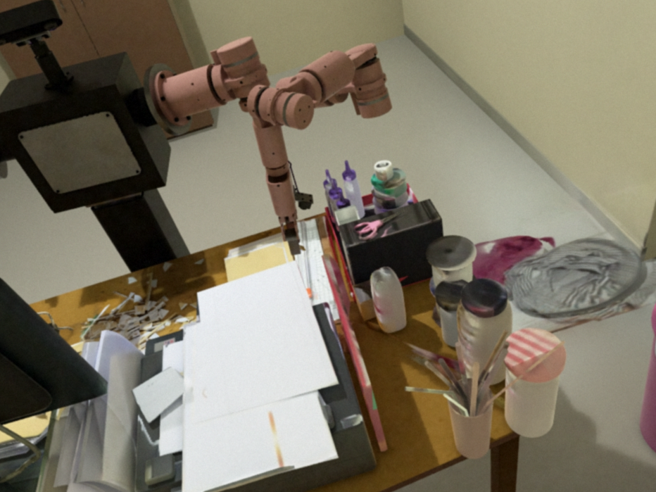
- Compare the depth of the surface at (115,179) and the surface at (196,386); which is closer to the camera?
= surface at (196,386)
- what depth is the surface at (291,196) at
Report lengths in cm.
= 104.2
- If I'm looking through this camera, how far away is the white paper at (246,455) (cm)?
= 83.0
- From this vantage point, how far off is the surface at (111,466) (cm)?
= 86.5
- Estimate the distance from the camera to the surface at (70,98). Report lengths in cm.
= 121.3
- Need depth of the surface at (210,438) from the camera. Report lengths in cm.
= 86.3
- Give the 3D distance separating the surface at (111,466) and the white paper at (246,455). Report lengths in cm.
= 21.8
